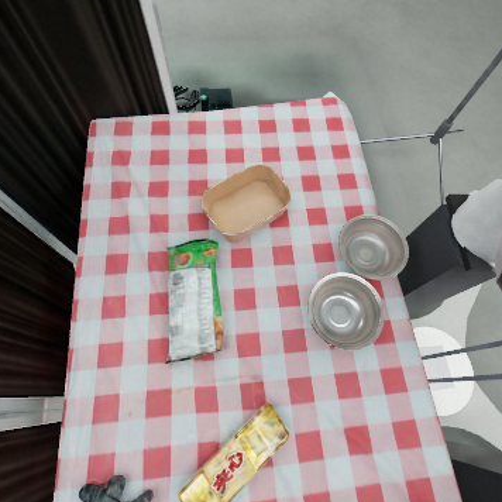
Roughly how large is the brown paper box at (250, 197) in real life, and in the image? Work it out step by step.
Physical size ~ 16.4 cm
Edges: (211, 222), (281, 178)
Apparent size = sqrt((281 - 211)**2 + (222 - 178)**2) = 83 px
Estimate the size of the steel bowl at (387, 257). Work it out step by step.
Physical size ~ 13.3 cm
Edges: (347, 221), (399, 273)
Apparent size = sqrt((399 - 347)**2 + (273 - 221)**2) = 74 px
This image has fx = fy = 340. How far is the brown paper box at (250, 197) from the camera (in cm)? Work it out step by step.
Distance from the camera = focal length * physical size / apparent size = 340 * 16.4 / 83 = 67.2 cm
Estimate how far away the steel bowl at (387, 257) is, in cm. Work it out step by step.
Distance from the camera = focal length * physical size / apparent size = 340 * 13.3 / 74 = 61.1 cm
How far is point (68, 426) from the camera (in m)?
0.523
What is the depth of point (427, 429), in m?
0.558
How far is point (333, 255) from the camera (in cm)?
67.4
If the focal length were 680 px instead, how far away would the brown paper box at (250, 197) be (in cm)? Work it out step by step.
Distance from the camera = focal length * physical size / apparent size = 680 * 16.4 / 83 = 134.4 cm
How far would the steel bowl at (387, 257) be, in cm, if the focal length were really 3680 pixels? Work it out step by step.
Distance from the camera = focal length * physical size / apparent size = 3680 * 13.3 / 74 = 661.4 cm
